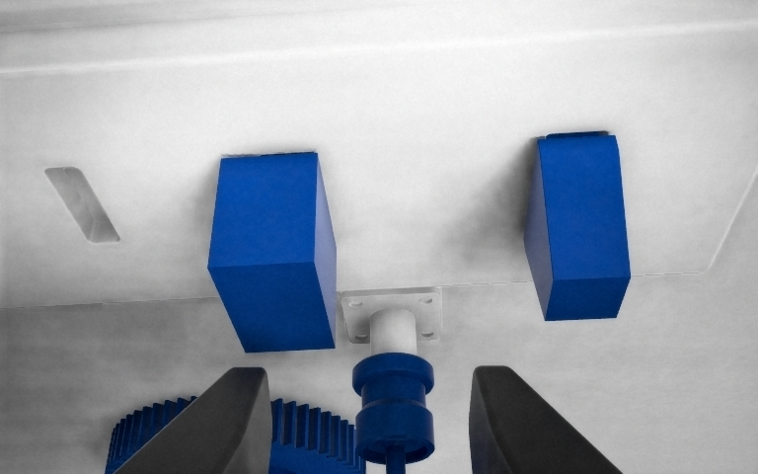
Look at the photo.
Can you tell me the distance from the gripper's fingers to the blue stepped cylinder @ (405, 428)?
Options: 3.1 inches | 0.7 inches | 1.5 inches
1.5 inches
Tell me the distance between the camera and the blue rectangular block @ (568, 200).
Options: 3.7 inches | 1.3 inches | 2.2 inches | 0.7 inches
3.7 inches
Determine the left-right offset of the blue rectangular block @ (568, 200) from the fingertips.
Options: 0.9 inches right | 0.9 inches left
0.9 inches right
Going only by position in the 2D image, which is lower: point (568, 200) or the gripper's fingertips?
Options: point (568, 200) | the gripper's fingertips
the gripper's fingertips
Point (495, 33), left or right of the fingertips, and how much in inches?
0.5 inches right
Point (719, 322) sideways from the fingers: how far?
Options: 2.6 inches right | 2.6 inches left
2.6 inches right
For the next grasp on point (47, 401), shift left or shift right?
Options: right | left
left
